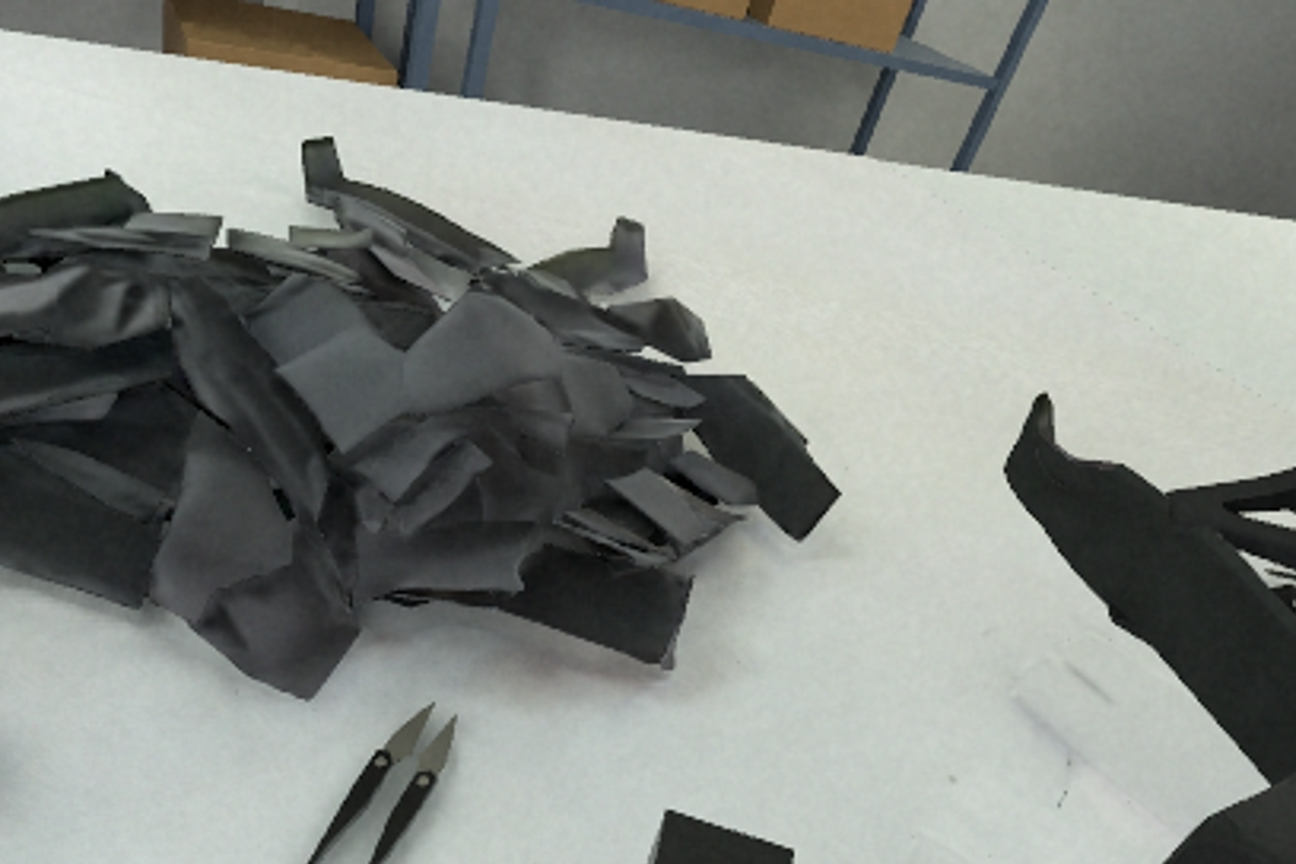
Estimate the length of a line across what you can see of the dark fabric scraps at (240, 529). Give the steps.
Physical size: about 19.0 cm
Opposite edges: (197, 276), (268, 686)
Apparent size = sqrt((268 - 197)^2 + (686 - 276)^2) = 416 px
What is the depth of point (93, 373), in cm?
44.6
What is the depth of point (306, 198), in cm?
77.3
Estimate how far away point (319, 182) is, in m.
0.78
